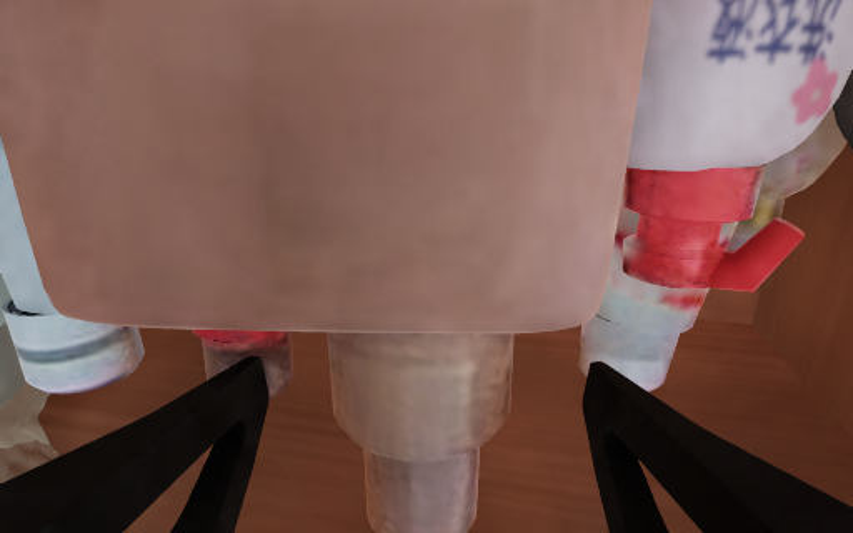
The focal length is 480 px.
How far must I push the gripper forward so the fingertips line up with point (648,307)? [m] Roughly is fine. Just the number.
0.06

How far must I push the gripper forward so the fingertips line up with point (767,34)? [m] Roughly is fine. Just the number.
0.02

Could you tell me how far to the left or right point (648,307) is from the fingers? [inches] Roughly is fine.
3 right

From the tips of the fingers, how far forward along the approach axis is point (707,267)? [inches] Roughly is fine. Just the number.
1

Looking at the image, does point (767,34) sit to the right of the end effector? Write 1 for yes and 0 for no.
1

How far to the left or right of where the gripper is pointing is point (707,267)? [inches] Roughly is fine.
3 right

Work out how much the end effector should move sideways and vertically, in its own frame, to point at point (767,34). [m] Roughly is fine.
0.07 right, 0.07 up

